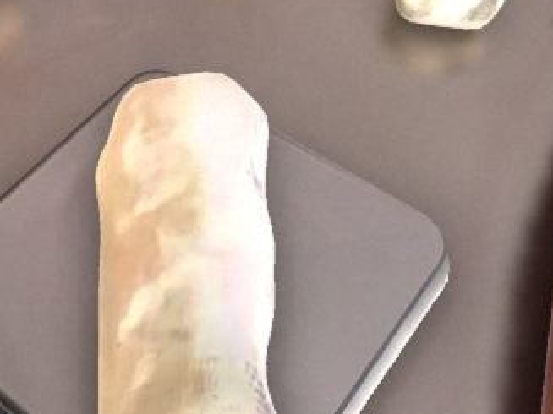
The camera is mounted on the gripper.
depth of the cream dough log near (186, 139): 0.162 m
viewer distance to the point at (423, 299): 0.186 m
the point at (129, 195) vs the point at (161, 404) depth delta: 0.031 m
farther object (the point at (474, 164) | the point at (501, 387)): the point at (474, 164)
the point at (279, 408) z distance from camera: 0.146 m
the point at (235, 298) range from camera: 0.136 m
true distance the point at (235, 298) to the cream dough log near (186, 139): 0.051 m
